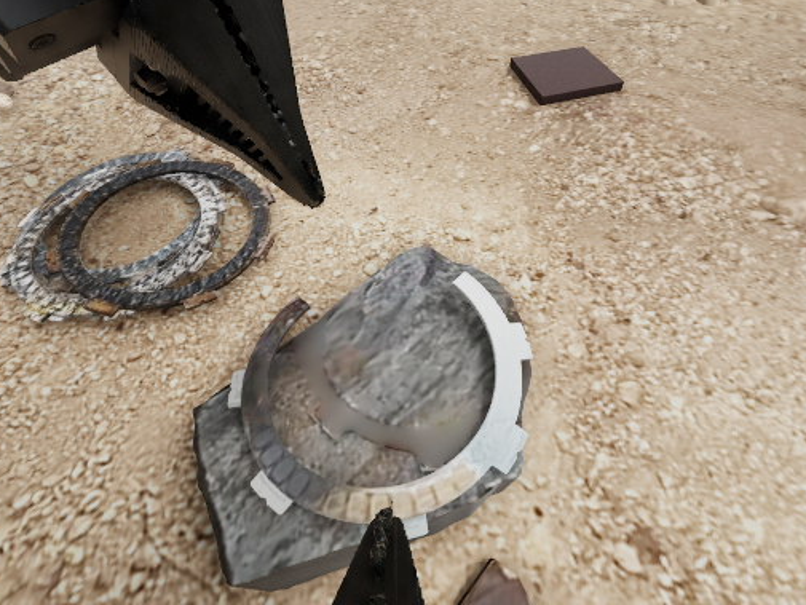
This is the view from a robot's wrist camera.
Question: Is the gripper pointing at the broken clutch plate at (291, 476) tightly enough, meaning within 0.017 metres? Yes or no?
Answer: No.

Question: Give the two-axis move, ignoring depth, that centers the gripper on the brown tile at (581, 67). [m]
Answer: Right by 0.154 metres and up by 0.153 metres.

Question: What horizontal-and-vertical displacement aligns the gripper with the spot at (521, 216)? [m]
Answer: Right by 0.075 metres and up by 0.043 metres.

Question: Estimate the camera's range to the mottled clutch plate at (29, 291). [m]
Answer: 0.205 metres.

Question: Tell me the up/down offset of the mottled grey clutch plate at (141, 267) relative to the end effector's line of sight in the wrist image. [m]
Answer: Up by 0.018 metres.

Question: What would it take, sideways and vertically, for the arm to point at the mottled clutch plate at (29, 291)? [m]
Answer: Left by 0.199 metres and up by 0.010 metres.

